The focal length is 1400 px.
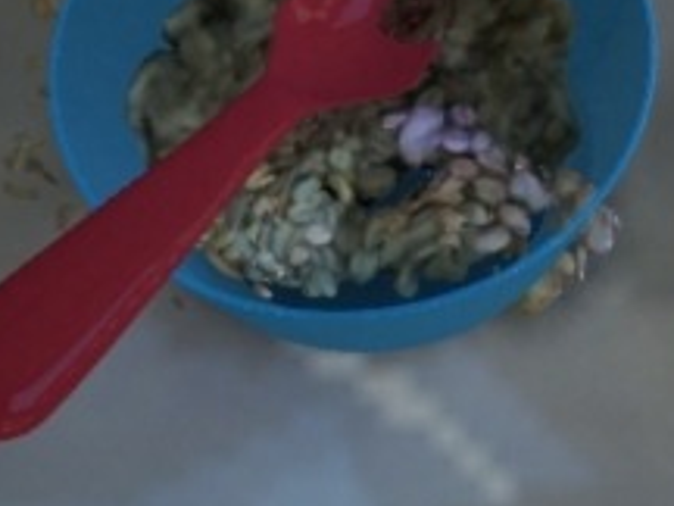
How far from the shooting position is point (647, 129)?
0.316 metres

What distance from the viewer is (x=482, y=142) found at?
0.307m

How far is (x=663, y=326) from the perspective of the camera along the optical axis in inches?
11.58

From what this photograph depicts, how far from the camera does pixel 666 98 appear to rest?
0.319m

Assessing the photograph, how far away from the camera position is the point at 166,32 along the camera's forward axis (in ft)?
1.046

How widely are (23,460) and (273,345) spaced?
5.6 cm

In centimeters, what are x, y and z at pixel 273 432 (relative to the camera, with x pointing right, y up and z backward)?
(-1.3, -3.7, -29.5)

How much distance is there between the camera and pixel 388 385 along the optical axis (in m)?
0.296

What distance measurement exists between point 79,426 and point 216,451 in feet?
0.098

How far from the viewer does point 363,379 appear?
29.8 centimetres

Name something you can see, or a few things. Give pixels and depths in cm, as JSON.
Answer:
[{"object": "red utensil", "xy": [335, 57], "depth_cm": 31.5}]

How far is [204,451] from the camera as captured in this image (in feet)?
0.970

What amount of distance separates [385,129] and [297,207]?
0.089ft

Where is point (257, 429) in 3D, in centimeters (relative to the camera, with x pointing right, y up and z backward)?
(-1.6, -3.6, -29.6)
